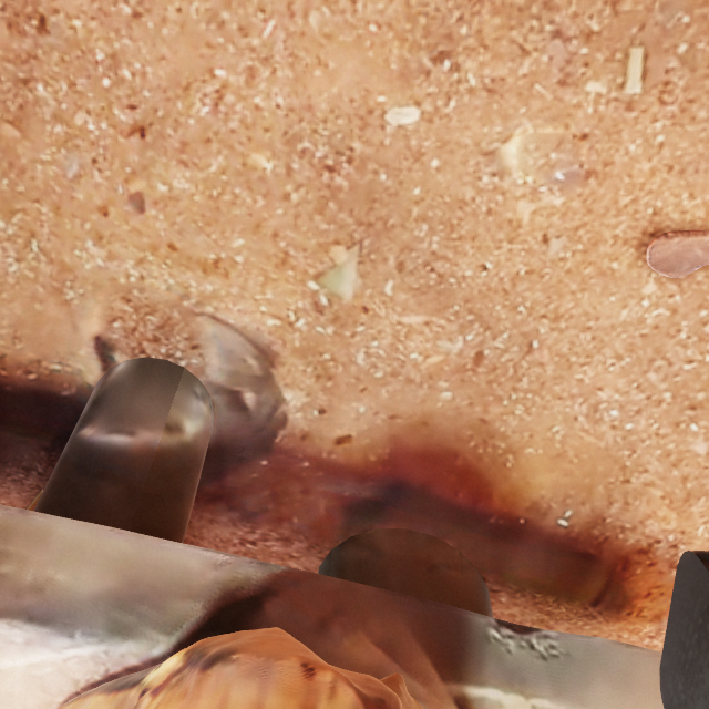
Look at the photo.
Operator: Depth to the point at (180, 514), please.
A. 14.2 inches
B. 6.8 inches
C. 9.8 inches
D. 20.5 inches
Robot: D
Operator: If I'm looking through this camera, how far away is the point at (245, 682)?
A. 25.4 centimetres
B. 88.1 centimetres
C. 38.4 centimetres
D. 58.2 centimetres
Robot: A
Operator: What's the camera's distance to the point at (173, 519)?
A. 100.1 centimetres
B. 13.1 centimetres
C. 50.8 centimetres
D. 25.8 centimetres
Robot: C
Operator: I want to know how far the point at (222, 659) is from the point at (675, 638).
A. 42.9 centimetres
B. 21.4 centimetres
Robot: B
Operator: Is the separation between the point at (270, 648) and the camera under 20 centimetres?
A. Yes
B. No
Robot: B
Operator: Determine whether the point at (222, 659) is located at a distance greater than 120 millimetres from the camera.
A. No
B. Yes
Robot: B
